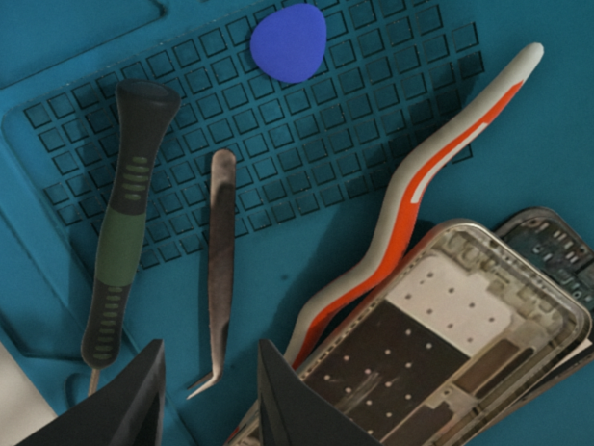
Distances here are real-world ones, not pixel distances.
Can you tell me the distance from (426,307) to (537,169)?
5.4 centimetres

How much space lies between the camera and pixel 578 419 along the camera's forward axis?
24.4 centimetres

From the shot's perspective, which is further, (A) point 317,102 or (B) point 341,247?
(B) point 341,247

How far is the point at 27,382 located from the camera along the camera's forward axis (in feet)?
0.721

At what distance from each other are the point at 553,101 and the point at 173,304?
13.3 cm

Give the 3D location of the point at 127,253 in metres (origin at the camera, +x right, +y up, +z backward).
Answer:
(-0.051, -0.009, -0.178)

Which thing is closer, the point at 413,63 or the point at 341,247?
the point at 413,63

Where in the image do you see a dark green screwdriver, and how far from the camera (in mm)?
(138,100), 155 mm

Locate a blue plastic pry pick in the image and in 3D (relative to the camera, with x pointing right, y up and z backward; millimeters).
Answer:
(301,39), at (1, 49, -166)

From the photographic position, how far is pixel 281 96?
175mm

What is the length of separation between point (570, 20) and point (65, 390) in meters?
0.205

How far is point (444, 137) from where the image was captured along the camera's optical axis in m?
0.173

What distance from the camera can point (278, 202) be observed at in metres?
0.191

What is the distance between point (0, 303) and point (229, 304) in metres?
0.081

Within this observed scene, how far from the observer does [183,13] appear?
6.32 inches

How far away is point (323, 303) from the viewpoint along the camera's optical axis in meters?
0.196

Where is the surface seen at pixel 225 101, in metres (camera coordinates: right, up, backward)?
(-0.021, 0.035, -0.175)

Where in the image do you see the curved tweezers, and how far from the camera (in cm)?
(218, 225), 19.0 cm

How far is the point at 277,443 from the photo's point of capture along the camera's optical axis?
0.117m
